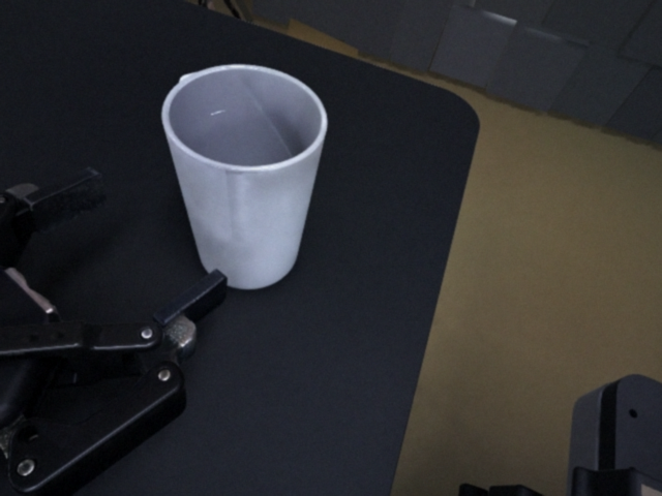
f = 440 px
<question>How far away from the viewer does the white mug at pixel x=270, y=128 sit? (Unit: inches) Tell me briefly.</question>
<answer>About 11.1 inches from the camera.</answer>
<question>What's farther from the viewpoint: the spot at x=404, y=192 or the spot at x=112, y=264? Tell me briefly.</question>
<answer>The more distant is the spot at x=404, y=192.</answer>
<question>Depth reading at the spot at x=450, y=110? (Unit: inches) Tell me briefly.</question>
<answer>Close to 18.4 inches.</answer>
